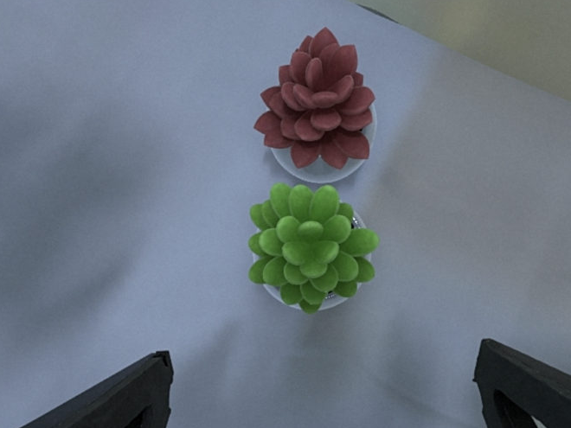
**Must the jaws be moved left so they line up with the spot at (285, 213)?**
yep

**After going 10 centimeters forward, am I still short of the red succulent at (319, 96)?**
nope

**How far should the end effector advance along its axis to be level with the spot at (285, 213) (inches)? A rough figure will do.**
3 inches

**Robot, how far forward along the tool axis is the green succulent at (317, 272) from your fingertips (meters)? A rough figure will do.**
0.04 meters

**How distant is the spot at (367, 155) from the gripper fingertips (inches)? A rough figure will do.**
4 inches

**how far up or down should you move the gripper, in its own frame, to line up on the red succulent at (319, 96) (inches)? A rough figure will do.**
up: 3 inches

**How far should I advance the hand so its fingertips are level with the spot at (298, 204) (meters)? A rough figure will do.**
0.07 meters

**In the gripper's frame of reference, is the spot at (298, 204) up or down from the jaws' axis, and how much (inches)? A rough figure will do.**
up: 1 inch

